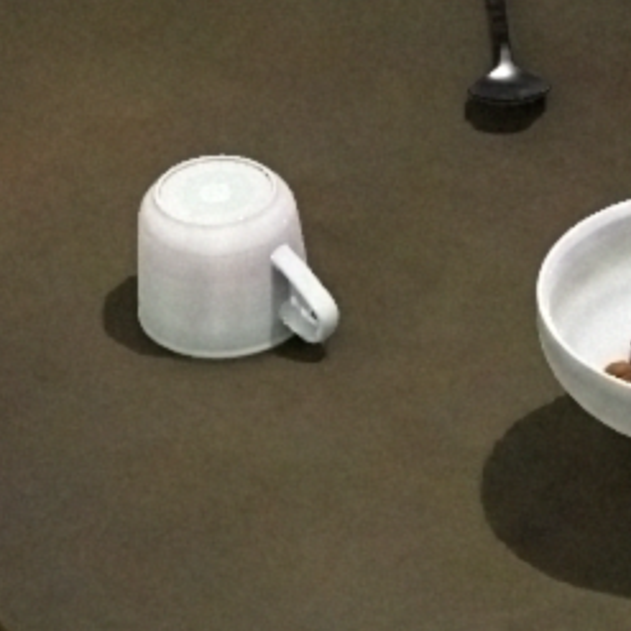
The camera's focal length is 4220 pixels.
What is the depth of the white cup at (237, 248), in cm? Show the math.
Actual size ≈ 10.4 cm
Edge pixels: (237, 156), (237, 357)
Apparent size = 357 - 156 = 201 px
Distance = focal length · actual size / apparent size = 4220 · 10.4 / 201 = 218.3 cm
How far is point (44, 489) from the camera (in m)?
2.062
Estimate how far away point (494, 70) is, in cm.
233.9
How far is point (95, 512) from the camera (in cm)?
204.6
